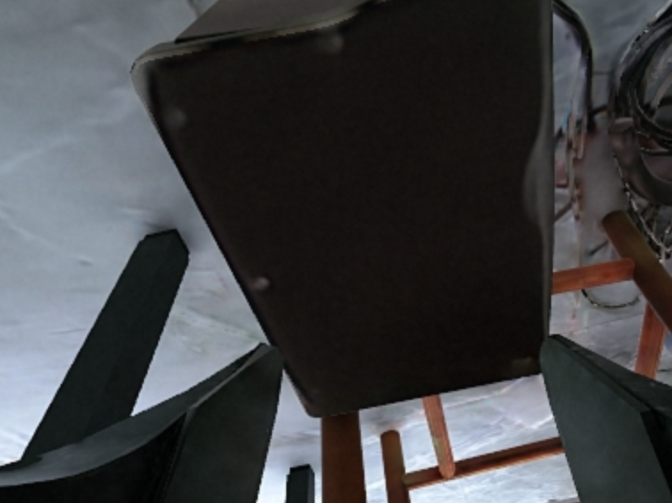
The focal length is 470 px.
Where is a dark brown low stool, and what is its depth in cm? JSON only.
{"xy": [370, 160], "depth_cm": 26.6}
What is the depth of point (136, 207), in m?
0.542
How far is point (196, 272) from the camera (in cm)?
60.6
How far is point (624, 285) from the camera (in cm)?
72.1
